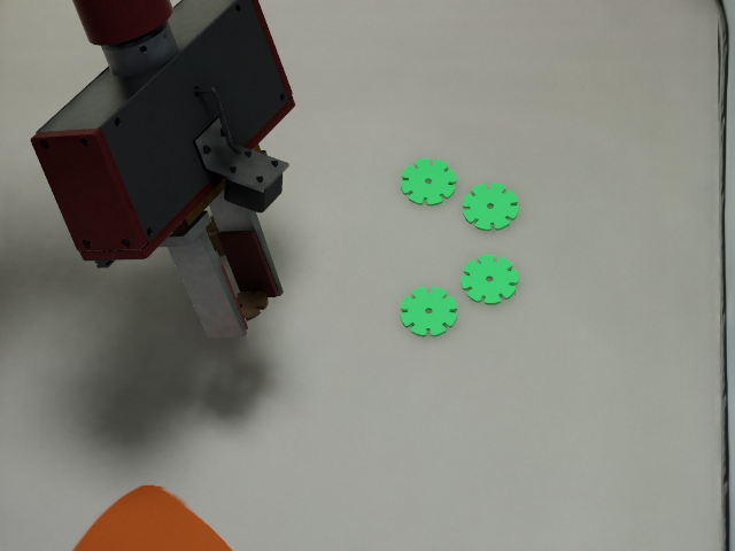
1. From where this photo was taken, how far away is the green snowflake block near column 500, row 214 in m?
1.53 meters
2. How far from the camera would you say point column 230, row 56 is in m?
1.38 meters
3. I want to know how far point column 163, row 145 is from the camera. In m, please.
1.33 meters
4. How far back from the lens is point column 277, row 111 in m?
1.41 meters
5. Measure the straight-line distance from point column 277, row 111 to the green snowflake block near column 500, row 214. In m, please.
0.18 meters
6. Where along the depth axis is point column 165, row 18, counting from the camera in m?
1.33 meters
7. Point column 163, row 145 is how far from point column 165, row 18 in m?
0.06 meters
